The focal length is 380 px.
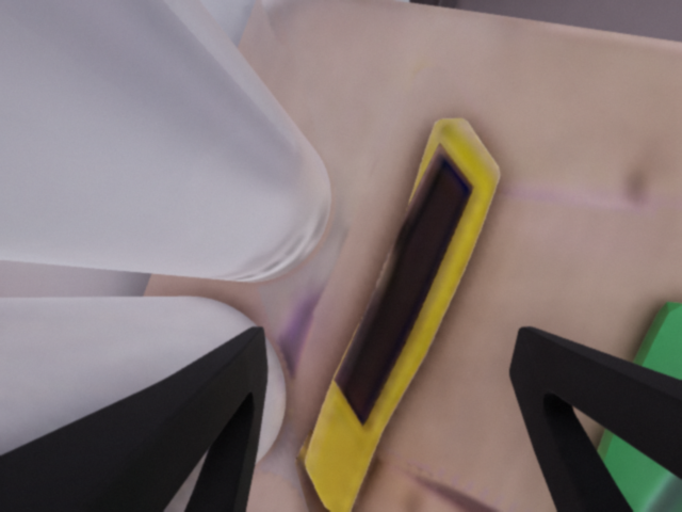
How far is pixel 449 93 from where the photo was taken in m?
0.151

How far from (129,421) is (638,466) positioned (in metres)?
0.148

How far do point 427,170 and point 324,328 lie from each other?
0.072m

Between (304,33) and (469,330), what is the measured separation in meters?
0.144

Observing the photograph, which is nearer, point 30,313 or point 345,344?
point 30,313

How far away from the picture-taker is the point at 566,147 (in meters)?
0.140

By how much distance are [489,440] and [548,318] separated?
48mm

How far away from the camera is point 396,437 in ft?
0.468

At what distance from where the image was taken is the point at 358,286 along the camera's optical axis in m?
0.152

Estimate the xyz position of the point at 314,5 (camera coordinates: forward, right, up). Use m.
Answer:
(0.169, -0.012, 0.111)

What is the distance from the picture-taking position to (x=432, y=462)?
0.139 meters

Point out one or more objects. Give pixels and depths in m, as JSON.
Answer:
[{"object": "yellow utility knife", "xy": [362, 410], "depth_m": 0.132}]

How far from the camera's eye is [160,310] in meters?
0.118

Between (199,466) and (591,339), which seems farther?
(591,339)

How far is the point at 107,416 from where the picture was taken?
4.3 centimetres

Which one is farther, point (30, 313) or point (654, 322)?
point (654, 322)

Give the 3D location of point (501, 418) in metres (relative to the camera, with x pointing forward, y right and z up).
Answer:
(0.135, 0.057, -0.058)

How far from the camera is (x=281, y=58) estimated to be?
170 mm
